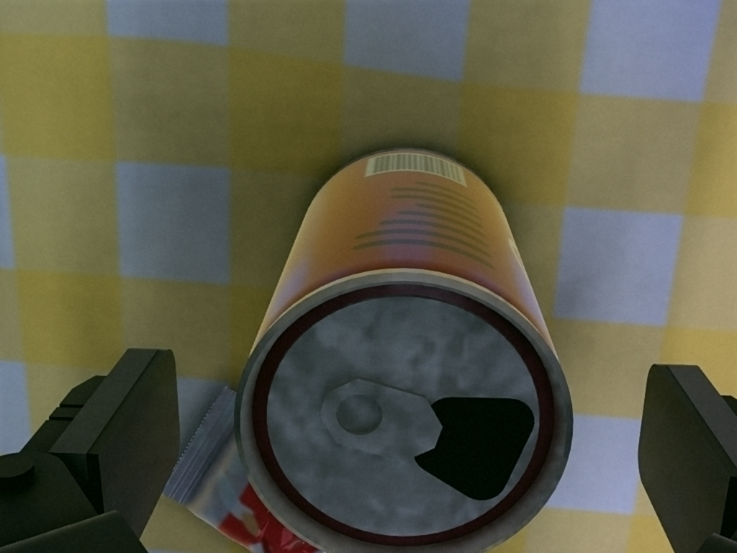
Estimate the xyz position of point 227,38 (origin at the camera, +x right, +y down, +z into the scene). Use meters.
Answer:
(-0.032, -0.054, 0.194)

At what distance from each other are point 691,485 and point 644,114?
101mm

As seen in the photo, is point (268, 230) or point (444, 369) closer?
point (444, 369)

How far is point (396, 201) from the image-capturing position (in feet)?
0.503

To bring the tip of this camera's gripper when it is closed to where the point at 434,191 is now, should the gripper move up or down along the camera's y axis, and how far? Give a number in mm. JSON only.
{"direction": "up", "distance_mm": 37}

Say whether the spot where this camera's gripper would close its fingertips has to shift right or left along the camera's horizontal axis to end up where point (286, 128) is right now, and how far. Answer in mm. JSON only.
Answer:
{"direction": "left", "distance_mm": 26}

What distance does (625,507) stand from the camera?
0.232 meters

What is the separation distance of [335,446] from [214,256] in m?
0.092

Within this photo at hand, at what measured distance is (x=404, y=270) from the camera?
120 mm

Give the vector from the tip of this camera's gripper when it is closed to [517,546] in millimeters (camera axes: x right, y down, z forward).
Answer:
(34, 54, 86)

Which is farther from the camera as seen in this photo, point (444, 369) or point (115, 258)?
point (115, 258)

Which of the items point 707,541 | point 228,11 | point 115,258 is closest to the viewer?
point 707,541

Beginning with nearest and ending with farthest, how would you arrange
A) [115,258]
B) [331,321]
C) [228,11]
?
[331,321], [228,11], [115,258]

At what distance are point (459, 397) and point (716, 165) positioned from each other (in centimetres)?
10.7

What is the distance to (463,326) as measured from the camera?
124 mm

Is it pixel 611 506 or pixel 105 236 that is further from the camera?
pixel 611 506

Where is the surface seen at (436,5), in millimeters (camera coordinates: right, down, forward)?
(15, -60, 189)

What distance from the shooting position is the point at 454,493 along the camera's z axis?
134 mm

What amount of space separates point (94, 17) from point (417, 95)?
0.075m

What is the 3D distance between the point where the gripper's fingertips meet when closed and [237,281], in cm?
7.6

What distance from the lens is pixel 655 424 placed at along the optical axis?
5.49 inches

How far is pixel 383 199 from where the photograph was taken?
0.156 meters

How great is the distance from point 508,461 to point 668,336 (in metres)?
0.099

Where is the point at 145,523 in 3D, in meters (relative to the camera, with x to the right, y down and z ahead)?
(-0.034, 0.038, 0.133)

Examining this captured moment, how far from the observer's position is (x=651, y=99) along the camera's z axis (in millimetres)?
194

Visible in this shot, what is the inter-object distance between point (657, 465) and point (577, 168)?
8.4 centimetres

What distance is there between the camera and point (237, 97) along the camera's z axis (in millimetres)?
199
